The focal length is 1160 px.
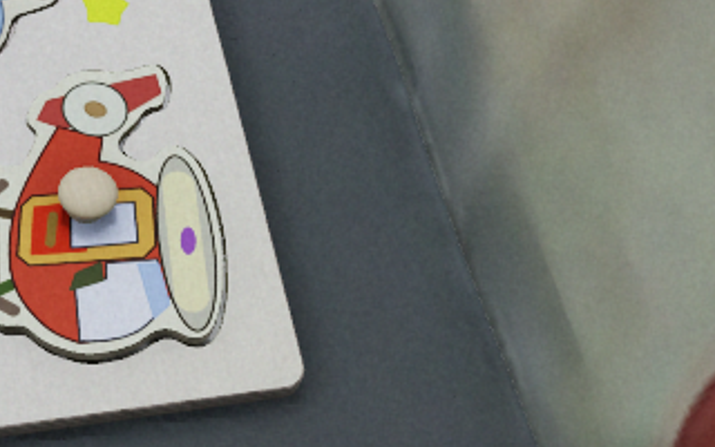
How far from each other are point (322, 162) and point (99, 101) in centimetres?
6.1

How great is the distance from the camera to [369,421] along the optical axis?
0.272 meters

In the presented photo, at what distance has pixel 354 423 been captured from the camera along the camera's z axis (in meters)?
0.271

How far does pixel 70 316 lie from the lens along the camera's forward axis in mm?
255

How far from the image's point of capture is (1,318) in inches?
9.87

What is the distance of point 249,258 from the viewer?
277mm

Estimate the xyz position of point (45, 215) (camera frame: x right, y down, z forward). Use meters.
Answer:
(-0.073, -0.002, 0.267)

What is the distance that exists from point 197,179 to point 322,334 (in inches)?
1.88

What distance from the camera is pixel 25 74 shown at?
286 mm

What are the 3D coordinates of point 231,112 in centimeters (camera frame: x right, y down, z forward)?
(-3.2, -2.8, 29.7)

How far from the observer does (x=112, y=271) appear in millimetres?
264

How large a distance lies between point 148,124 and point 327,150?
0.162 ft

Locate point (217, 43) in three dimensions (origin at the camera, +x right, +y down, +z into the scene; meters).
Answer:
(-0.037, -0.048, 0.307)

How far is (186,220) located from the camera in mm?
276

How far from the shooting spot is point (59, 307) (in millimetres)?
256
